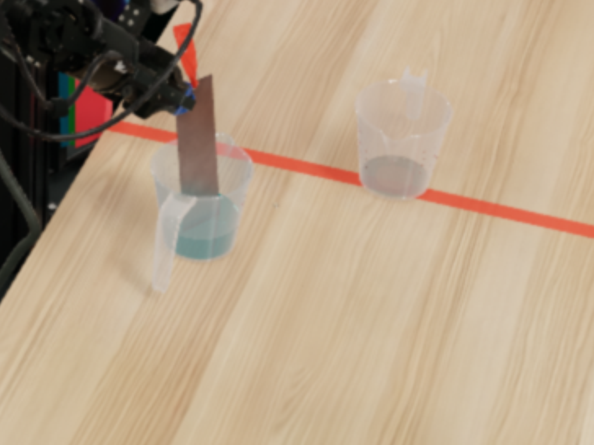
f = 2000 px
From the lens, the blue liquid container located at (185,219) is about 6.0 feet away.
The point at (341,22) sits 7.2 feet from the camera.
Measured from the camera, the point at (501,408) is 5.7 feet away.
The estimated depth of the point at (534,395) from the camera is 5.7 feet.
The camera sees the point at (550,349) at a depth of 5.9 feet.
